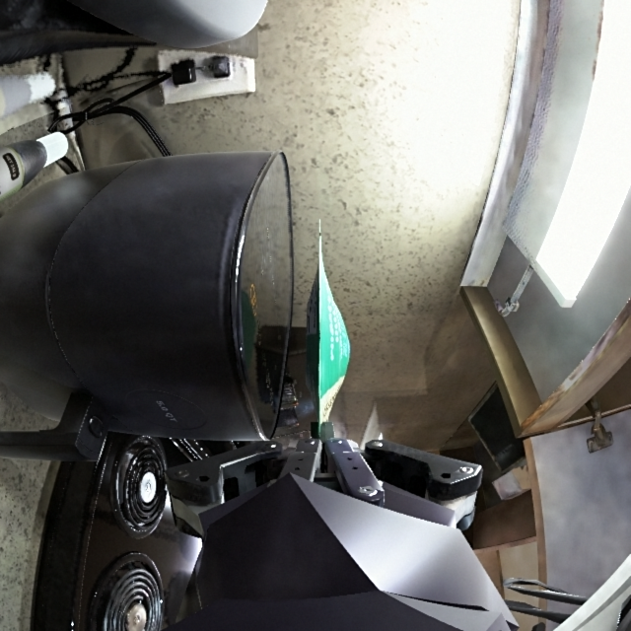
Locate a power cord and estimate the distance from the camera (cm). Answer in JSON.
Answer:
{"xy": [159, 140], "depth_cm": 31.4}

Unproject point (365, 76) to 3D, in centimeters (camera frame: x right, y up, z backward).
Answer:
(5.6, 27.1, -28.2)

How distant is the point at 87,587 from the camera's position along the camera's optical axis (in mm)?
207

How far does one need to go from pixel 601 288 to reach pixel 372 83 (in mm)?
340

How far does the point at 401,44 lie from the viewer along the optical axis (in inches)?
9.86

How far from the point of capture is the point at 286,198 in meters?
0.341

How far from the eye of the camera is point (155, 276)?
0.520 feet

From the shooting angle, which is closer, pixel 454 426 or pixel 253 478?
pixel 253 478

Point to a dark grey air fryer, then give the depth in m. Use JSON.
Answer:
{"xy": [128, 270], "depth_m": 0.158}

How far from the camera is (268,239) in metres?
0.251

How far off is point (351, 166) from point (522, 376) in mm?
364

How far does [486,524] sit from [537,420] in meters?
0.781

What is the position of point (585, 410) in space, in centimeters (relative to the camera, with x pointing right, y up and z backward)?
(38.4, -13.5, -31.7)

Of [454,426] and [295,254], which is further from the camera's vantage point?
[454,426]

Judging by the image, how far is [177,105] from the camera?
295 millimetres

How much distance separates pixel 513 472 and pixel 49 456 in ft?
2.890

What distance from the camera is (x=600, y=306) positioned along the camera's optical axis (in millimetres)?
238

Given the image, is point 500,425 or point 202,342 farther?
point 500,425

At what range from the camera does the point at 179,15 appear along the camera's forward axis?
4.4 cm
